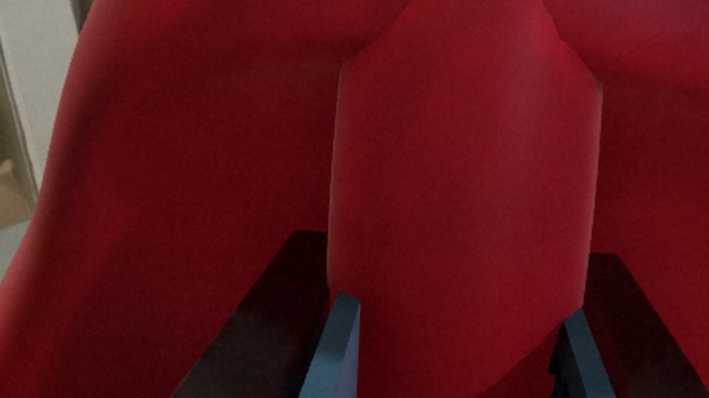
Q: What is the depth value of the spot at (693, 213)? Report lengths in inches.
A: Approximately 4 in
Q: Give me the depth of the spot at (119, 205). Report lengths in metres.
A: Approximately 0.10 m
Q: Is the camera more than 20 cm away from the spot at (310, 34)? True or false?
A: False
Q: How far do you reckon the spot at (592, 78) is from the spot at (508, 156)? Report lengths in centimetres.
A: Approximately 1 cm
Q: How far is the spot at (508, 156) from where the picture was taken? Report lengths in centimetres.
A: Approximately 7 cm
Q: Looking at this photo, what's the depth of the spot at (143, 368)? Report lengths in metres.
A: Approximately 0.11 m
